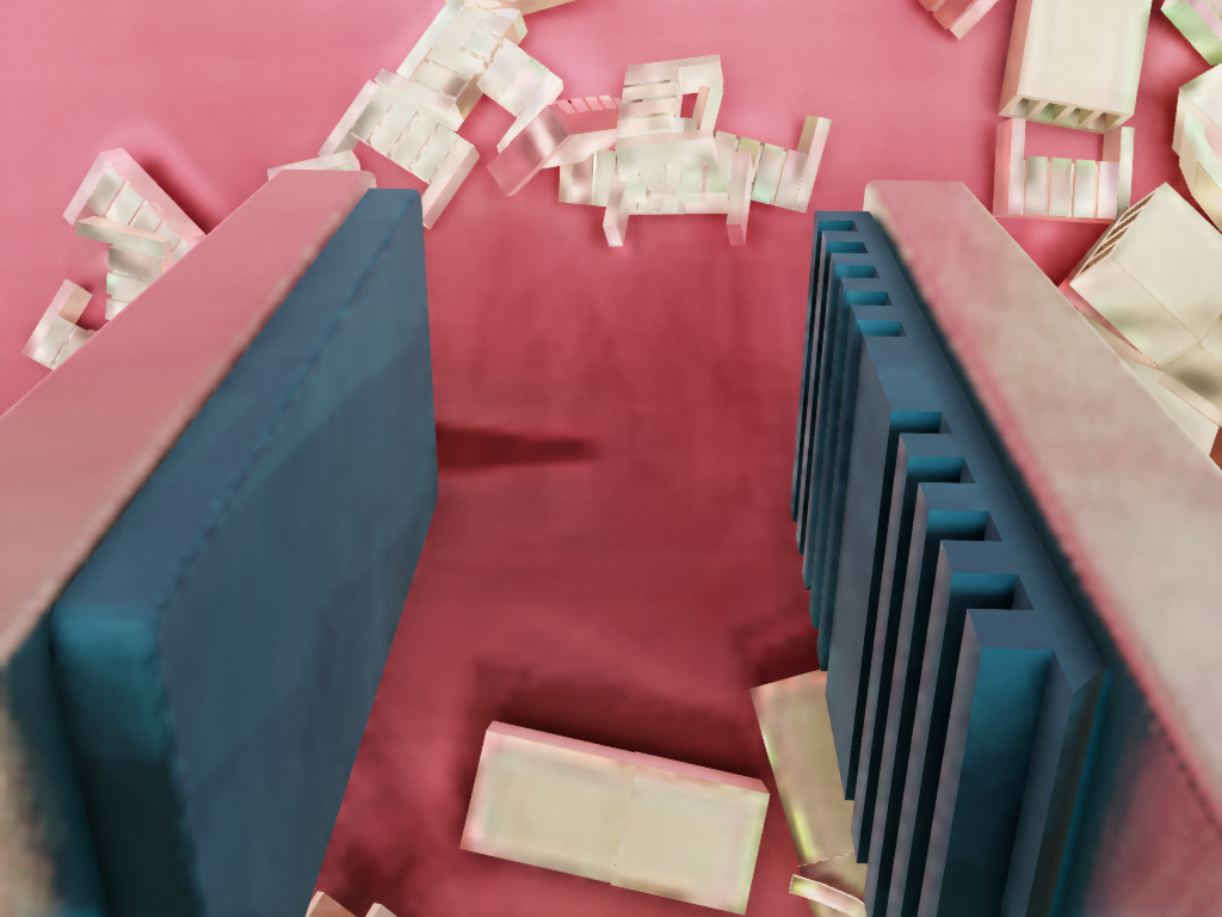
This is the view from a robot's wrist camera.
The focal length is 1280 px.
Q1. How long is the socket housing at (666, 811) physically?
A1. 24 mm

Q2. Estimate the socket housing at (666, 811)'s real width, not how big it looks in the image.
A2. 11 mm

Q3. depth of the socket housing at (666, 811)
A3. 104 mm

